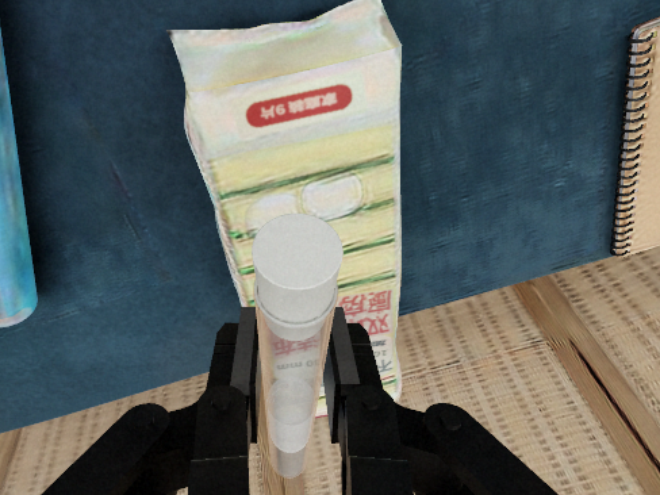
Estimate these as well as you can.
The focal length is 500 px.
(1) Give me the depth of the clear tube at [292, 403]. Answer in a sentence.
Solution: The depth is 0.164 m.
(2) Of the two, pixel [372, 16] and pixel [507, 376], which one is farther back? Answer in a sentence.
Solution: My answer is pixel [507, 376].
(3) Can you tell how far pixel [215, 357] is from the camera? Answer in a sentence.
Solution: Its depth is about 0.146 m.
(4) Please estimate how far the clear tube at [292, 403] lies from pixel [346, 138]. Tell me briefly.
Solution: ~0.149 m
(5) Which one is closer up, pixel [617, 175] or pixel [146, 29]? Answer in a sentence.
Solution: It looks like pixel [146, 29] is nearer.
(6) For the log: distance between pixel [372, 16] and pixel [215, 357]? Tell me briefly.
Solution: About 0.194 m, straight-line.
